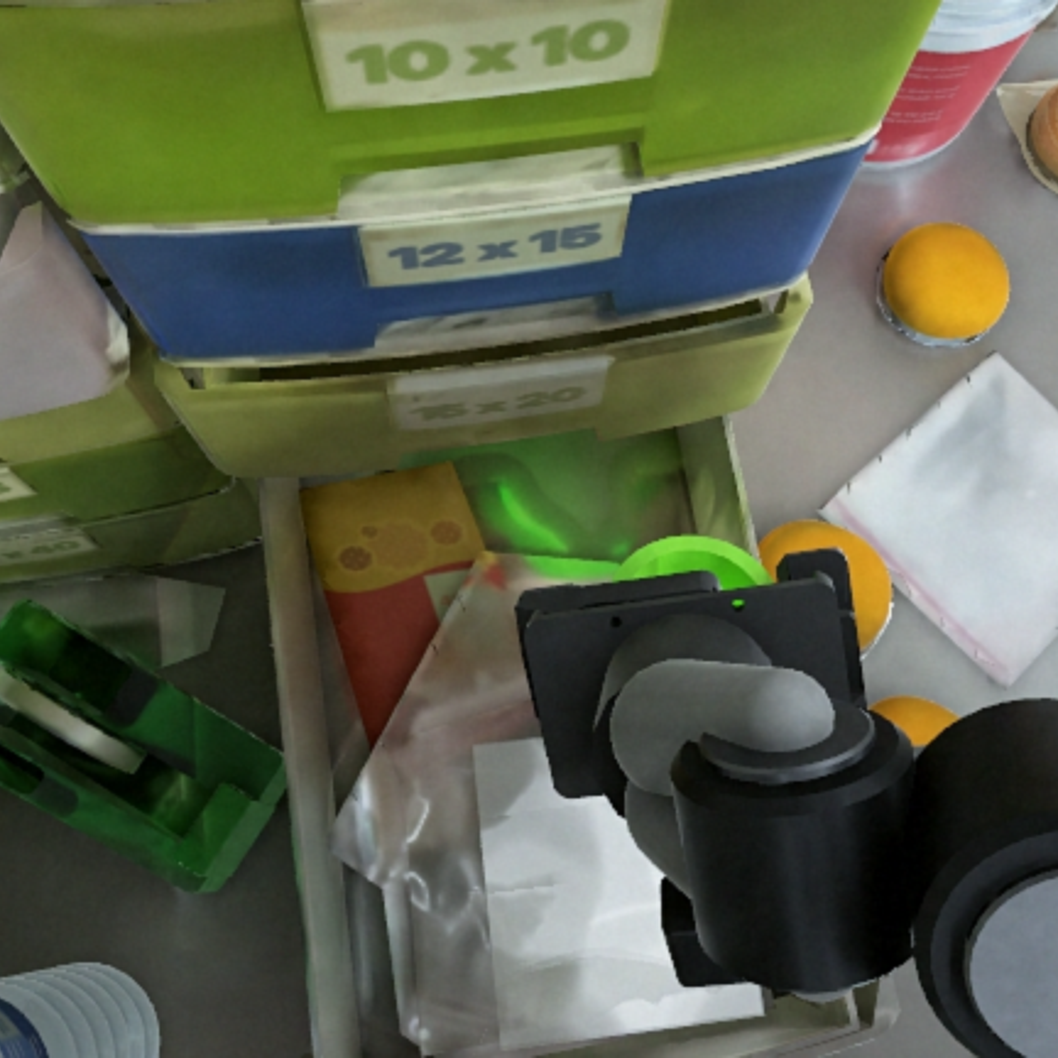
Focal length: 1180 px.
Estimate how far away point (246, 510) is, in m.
0.67
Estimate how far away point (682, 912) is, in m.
0.39
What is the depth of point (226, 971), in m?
0.66
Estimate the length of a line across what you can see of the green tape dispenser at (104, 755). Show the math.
True size ~ 8.7 cm
Opposite edges: (66, 822), (153, 671)
Size in the image = sqrt((153 - 66)**2 + (822 - 671)**2) = 174 px
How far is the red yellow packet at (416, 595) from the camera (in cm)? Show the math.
True size ~ 6.8 cm
Opposite edges: (333, 620), (462, 582)
Size in the image = sqrt((462 - 333)**2 + (620 - 582)**2) = 134 px
Distance from the camera = focal length * true size / size in the image = 1180 * 6.8 / 134 = 59.9 cm
